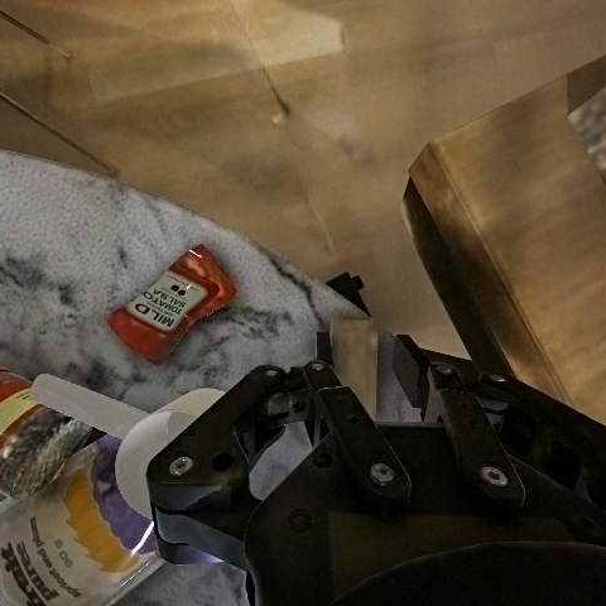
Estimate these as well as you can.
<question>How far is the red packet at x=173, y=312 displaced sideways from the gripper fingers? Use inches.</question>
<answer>4.1 inches left, more or less.</answer>
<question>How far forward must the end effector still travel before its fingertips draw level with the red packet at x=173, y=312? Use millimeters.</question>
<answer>5 millimeters in the pointing direction.</answer>
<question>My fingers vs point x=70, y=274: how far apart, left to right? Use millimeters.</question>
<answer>Approximately 169 millimeters left.</answer>
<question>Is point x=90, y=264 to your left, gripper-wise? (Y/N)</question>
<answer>Y.</answer>
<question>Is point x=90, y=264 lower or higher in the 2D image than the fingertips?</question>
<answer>In the 2D image, point x=90, y=264 appears higher than the fingertips.</answer>
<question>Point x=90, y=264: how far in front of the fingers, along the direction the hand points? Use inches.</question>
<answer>Estimated 0.9 inches.</answer>
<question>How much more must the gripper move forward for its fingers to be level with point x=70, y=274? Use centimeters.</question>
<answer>Point x=70, y=274 is 2.1 centimeters ahead.</answer>
